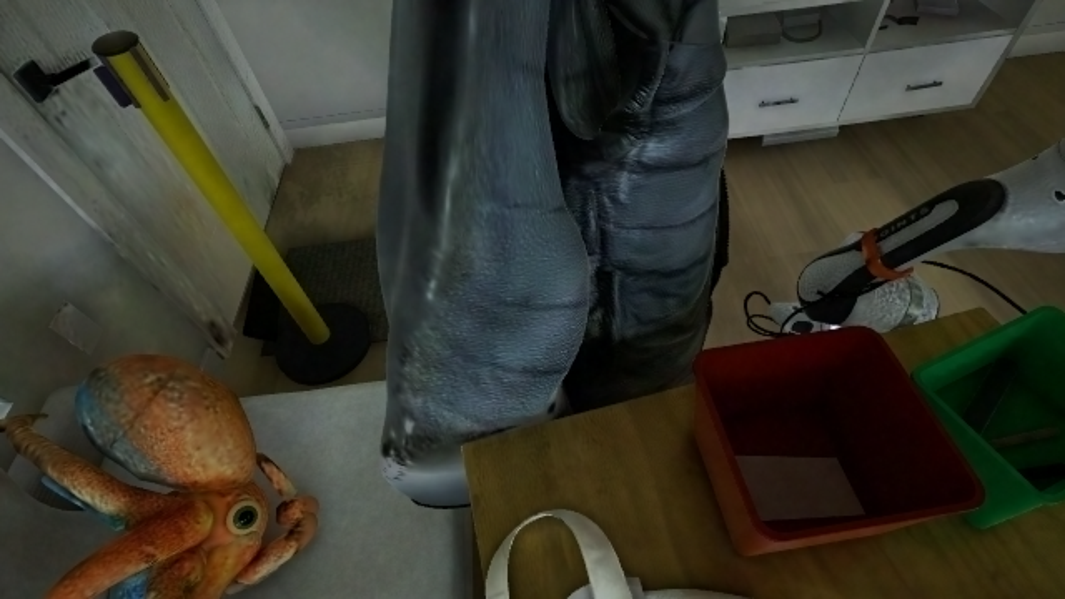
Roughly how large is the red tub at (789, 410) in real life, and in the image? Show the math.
Real span ~ 13.6 cm
Edge pixels: (816, 331), (852, 538)
Span in the image = sqrt((852 - 816)**2 + (538 - 331)**2) = 210 px
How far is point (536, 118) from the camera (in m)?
0.293
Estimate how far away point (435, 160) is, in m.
0.325
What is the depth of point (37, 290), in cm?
108.7
